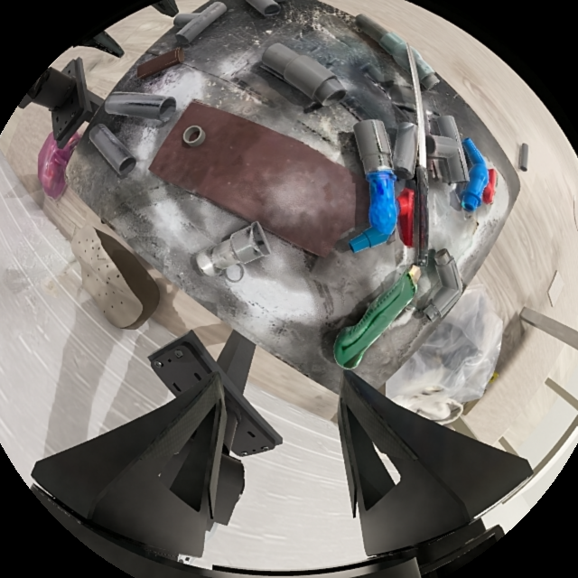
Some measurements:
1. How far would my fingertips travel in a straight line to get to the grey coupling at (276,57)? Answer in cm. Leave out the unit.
28.6
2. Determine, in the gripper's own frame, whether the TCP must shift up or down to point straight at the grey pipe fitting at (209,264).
up
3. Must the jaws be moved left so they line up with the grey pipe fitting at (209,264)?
yep
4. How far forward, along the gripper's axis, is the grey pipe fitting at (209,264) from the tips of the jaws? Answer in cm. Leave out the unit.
12.8
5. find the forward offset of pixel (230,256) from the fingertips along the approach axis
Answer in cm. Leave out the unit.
13.0
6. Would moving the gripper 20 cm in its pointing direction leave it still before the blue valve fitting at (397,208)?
nope
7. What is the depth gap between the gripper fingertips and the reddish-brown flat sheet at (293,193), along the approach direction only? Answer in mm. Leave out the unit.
159
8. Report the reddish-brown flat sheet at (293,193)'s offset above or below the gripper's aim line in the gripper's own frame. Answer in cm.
8.5 up
